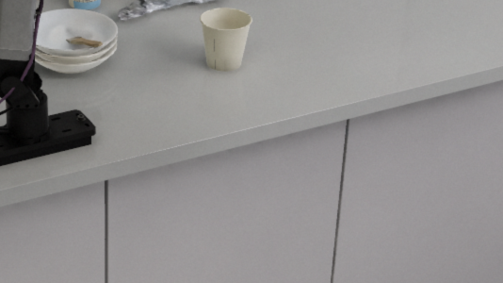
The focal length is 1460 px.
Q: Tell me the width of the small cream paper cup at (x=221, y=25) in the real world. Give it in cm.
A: 7
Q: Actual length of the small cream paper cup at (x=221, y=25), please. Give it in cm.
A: 11
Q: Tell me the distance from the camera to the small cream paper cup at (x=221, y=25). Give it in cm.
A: 246
